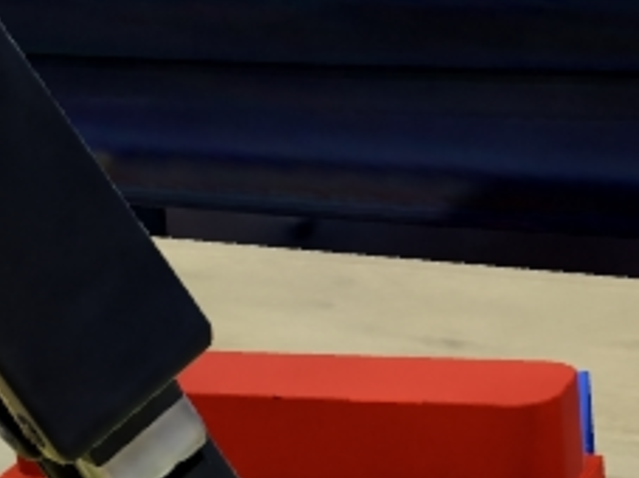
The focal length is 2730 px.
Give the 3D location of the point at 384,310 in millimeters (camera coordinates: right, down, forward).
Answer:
(19, 21, 817)

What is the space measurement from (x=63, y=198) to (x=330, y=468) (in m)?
0.22

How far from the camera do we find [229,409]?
1.849 ft

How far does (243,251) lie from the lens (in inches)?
35.26

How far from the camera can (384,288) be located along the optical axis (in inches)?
33.06

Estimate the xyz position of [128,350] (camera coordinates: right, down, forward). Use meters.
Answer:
(-0.025, 0.015, 0.358)

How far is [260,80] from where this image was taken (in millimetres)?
1049

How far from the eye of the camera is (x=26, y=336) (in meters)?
0.35

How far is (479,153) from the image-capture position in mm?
1005

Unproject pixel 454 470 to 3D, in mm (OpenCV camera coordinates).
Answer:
(27, 46, 549)

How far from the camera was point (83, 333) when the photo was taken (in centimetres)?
35.4

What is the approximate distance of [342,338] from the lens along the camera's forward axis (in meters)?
0.79

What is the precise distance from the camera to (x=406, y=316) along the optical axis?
809 mm
